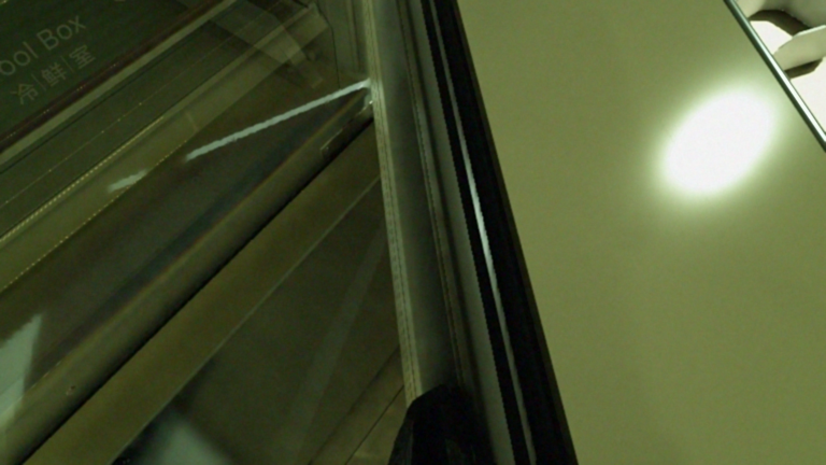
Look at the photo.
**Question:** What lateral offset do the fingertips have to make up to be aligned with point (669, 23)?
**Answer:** 1.7 inches to the right

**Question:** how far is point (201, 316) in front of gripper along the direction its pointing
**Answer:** 13.7 inches

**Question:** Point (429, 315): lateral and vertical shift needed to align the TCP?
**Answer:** 0.1 inches to the left; 0.5 inches up

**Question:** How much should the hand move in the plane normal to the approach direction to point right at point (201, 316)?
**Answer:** 8.3 inches to the left; 4.8 inches down

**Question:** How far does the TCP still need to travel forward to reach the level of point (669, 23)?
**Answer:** 0.9 inches

